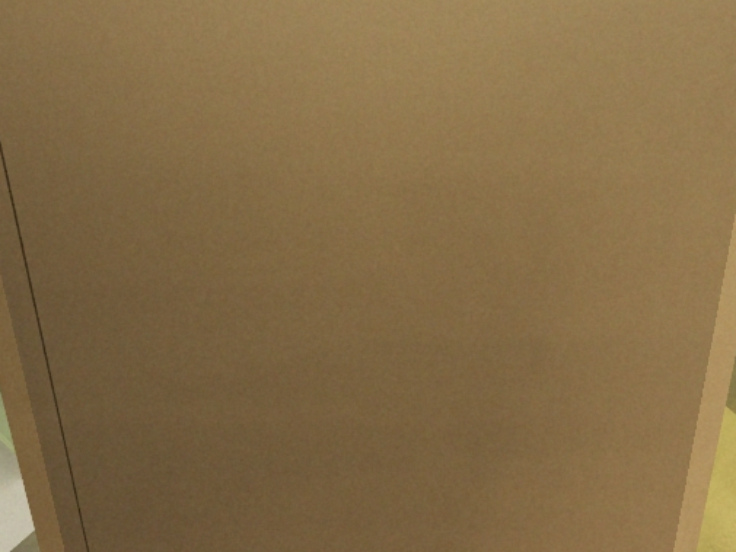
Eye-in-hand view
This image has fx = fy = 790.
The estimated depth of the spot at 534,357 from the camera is 1.7in.
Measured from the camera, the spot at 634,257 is 1.6in away.
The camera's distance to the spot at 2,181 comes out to 1.5in.
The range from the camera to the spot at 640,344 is 1.6in.
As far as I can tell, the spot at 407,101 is 1.4in from the camera.
